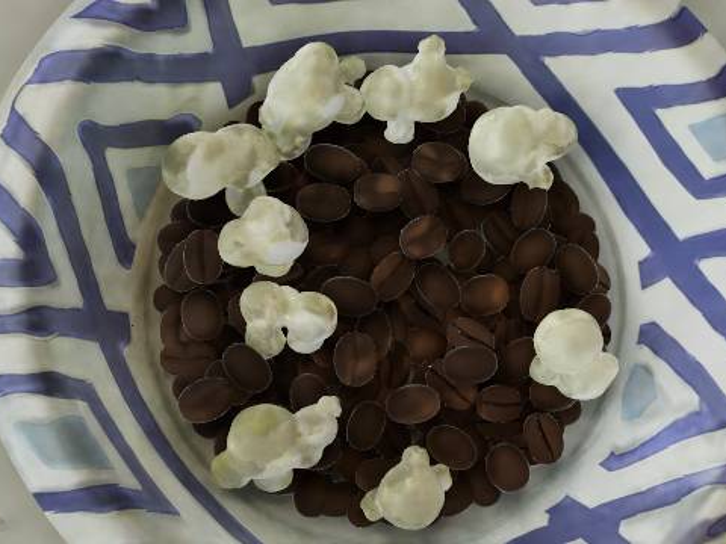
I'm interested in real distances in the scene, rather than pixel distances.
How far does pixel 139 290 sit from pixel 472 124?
76 mm

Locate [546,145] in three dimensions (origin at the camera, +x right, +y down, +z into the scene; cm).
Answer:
(3.6, -2.5, 21.9)

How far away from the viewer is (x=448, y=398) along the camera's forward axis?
0.714 ft

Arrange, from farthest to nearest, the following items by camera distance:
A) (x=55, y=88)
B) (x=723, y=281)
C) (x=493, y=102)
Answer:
(x=493, y=102) → (x=723, y=281) → (x=55, y=88)

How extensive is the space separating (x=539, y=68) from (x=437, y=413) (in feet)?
0.243

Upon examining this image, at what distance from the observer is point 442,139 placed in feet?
0.756

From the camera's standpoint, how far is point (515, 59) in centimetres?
22.8

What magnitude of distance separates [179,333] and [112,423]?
2.7 centimetres

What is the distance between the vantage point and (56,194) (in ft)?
0.626

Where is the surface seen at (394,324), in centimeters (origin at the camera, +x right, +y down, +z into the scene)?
(0.6, 1.0, 22.2)

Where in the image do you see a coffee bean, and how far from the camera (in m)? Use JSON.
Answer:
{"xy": [413, 242], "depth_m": 0.218}

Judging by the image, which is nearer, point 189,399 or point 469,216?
point 189,399

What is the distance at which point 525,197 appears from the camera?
0.226 m

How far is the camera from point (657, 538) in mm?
192

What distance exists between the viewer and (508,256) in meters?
0.228

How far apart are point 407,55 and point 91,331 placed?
87mm

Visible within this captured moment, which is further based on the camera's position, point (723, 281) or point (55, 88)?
point (723, 281)

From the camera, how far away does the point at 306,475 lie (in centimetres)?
21.4
